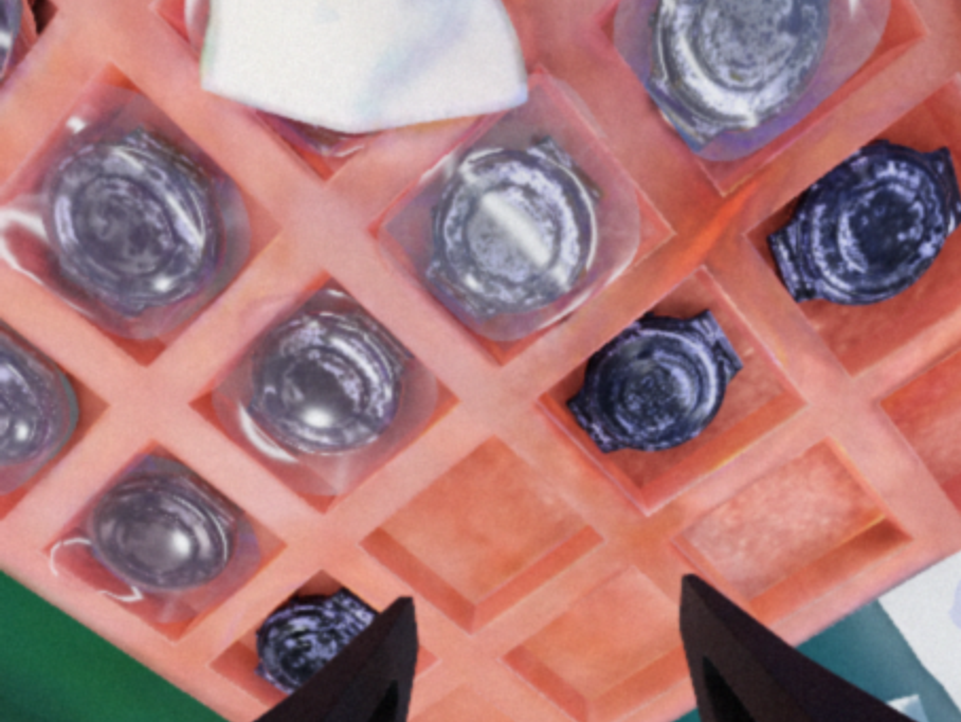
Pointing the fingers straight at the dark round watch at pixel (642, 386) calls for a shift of 31 mm right and 28 mm up.
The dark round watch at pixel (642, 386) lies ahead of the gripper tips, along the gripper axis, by 60 mm.
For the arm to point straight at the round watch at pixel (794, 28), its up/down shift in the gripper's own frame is 127 mm up.
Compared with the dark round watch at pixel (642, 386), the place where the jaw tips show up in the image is lower.
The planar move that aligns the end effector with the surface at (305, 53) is 59 mm left and 119 mm up.
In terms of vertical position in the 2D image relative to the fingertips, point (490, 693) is further down.
